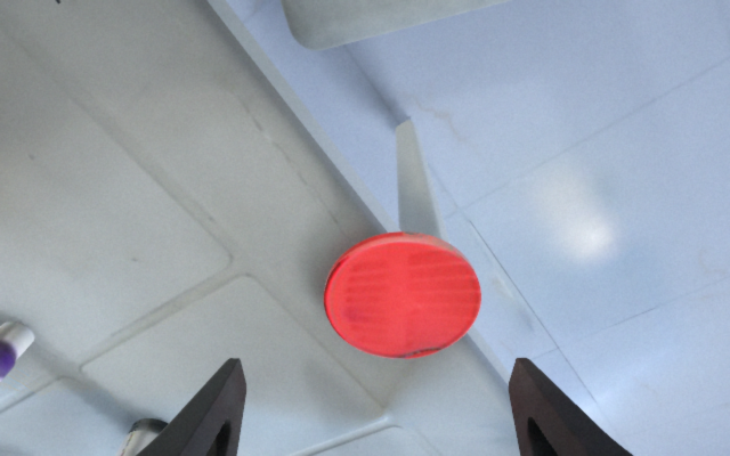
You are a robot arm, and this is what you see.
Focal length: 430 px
Which is farther from the spot the photo was taken from, the spot at (341,1) or the spot at (444,288)? Tell me briefly.
Answer: It's the spot at (341,1).
The spot at (447,334) or the spot at (424,214): which one is nearer the camera? Tell me briefly.
Answer: The spot at (447,334) is closer.
the spot at (492,2) vs the spot at (338,165), which is further away
Tell me briefly.
Answer: The spot at (492,2) is the more distant one.
Tell me the distance from the viewpoint to the round red disc located at (398,292). Give it in mm. Tell me briefly.
Answer: That's 135 mm.
